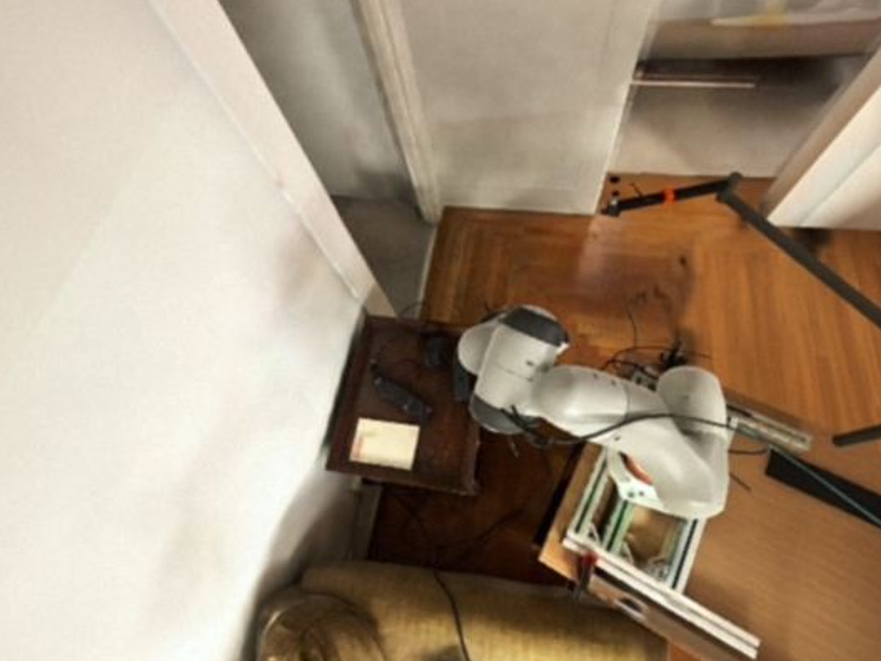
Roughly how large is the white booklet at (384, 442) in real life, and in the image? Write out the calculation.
Actual span ≈ 18.4 cm
Edges: (355, 438), (415, 448)
Apparent span = √((415 - 355)² + (448 - 438)²) = 61 px
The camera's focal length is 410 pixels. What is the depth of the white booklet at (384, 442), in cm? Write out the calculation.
Distance = focal length × actual span / apparent span = 410 × 18.4 / 61 = 123.7 cm
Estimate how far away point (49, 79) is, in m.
0.482
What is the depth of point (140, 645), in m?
0.686
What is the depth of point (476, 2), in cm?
140.6
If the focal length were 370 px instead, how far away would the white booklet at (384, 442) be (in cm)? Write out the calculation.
Distance = focal length × actual span / apparent span = 370 × 18.4 / 61 = 111.6 cm
